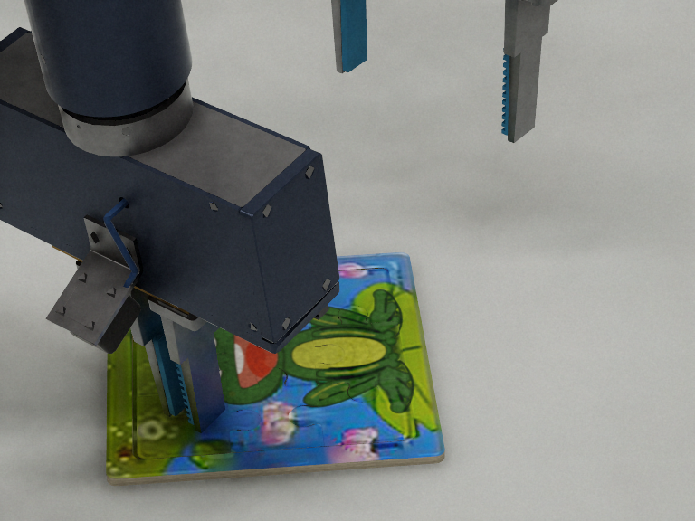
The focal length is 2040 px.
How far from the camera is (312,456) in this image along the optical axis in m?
0.898

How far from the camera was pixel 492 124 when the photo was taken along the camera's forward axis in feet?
3.649

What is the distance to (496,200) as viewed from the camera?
1056 mm

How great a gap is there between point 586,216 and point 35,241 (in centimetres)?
28.1

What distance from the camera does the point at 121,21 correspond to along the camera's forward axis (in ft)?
2.409

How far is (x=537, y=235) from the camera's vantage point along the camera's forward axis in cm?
103.2

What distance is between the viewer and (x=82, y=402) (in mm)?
936

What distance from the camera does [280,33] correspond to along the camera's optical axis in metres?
1.191

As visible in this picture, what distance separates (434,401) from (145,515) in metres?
0.143

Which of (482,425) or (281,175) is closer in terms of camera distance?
(281,175)

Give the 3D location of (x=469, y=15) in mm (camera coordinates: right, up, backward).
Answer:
(72, 144, -1204)

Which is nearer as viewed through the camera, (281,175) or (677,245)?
(281,175)

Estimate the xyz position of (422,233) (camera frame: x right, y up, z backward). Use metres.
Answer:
(0.038, 0.014, -1.034)

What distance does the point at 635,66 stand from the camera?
115.7 cm

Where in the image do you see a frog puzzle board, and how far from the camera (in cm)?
[401, 453], 89.8 cm

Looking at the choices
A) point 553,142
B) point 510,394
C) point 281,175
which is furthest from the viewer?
point 553,142
